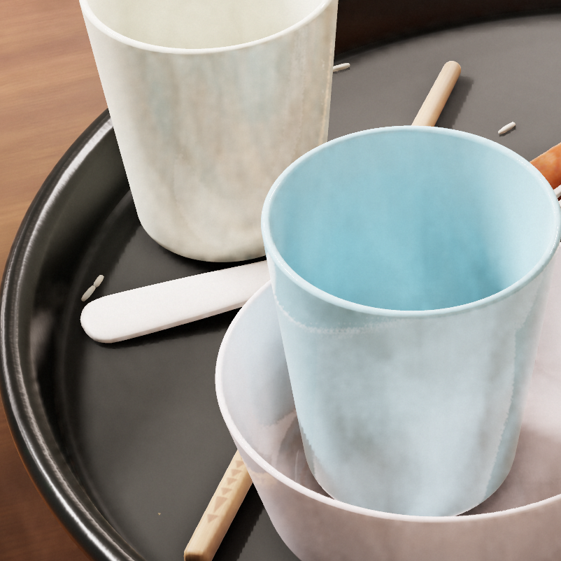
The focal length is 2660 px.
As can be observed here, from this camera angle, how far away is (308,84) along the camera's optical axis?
0.764 meters

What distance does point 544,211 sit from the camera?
676 mm

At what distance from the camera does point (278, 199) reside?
0.678m

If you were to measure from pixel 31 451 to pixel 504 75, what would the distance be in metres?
0.240

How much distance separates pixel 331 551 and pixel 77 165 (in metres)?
0.193

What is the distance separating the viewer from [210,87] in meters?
0.748

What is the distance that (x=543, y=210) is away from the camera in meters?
0.677

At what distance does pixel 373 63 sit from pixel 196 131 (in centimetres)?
13.7

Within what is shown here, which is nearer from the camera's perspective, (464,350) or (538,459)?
(464,350)

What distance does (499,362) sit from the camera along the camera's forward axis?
0.663 meters

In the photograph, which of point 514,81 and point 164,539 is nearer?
point 164,539

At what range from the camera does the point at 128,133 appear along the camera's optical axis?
0.776 m

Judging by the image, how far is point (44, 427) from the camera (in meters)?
0.721

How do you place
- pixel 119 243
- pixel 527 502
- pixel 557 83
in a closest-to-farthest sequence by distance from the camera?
pixel 527 502
pixel 119 243
pixel 557 83

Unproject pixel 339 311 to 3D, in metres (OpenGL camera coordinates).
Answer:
(0.014, -0.008, -0.645)

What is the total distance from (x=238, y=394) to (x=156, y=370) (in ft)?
0.227

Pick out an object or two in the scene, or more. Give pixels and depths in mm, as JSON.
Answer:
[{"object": "white fork", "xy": [206, 293], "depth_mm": 781}, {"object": "wooden chopstick", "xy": [229, 497], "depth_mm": 711}, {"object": "blue cup", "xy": [370, 243], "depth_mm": 713}]

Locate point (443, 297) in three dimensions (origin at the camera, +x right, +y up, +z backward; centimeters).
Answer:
(4.4, -0.5, -72.2)
